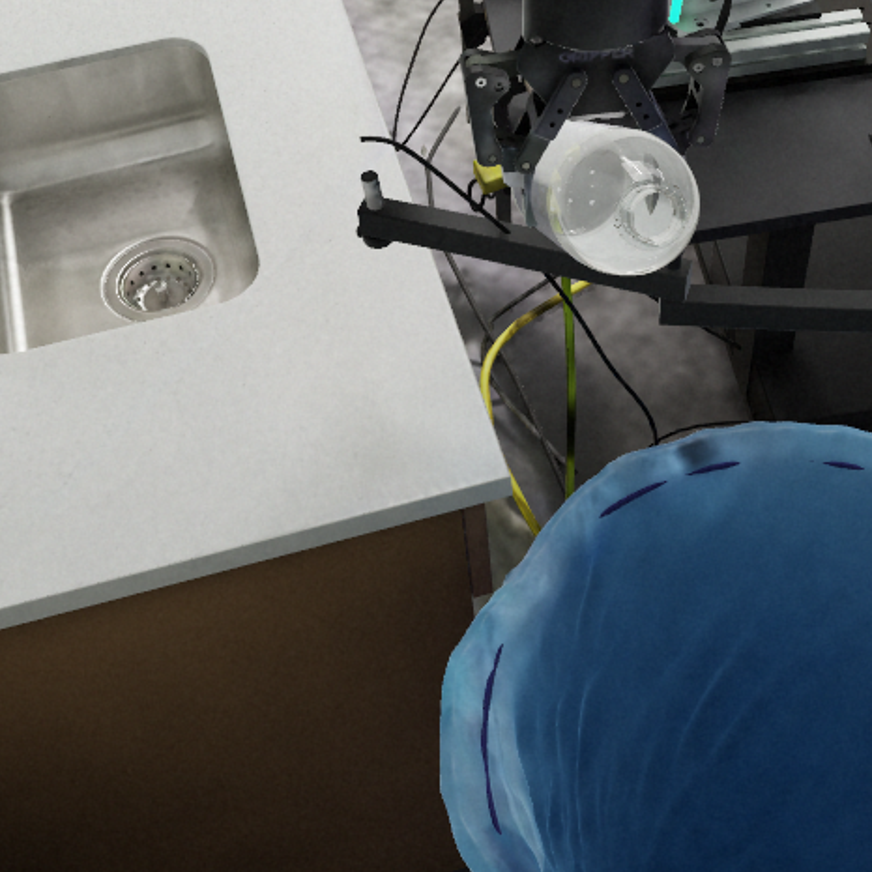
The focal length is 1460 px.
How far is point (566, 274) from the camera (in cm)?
109.2
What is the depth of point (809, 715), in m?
1.451
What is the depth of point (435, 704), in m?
1.469
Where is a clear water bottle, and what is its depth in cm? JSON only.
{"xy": [633, 189], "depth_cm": 65.1}
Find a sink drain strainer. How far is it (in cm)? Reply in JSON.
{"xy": [158, 302], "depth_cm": 154.2}
